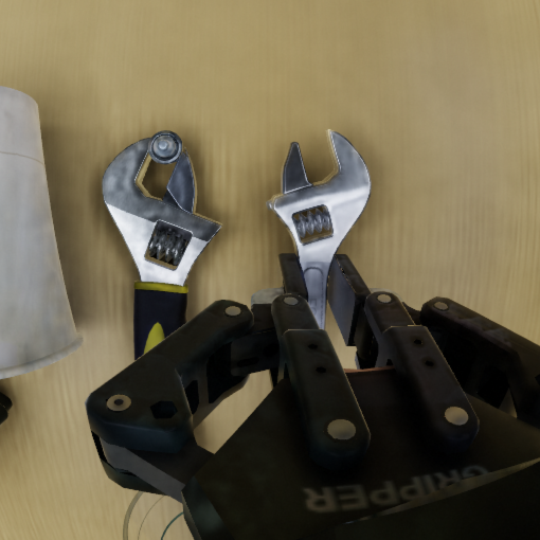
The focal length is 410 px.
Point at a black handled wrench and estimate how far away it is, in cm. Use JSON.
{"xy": [143, 210], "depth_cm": 17.4}
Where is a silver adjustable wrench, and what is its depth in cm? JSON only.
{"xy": [315, 252], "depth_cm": 16.4}
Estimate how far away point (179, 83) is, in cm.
18.2
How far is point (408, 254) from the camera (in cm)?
19.2
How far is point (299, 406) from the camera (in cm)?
8.1
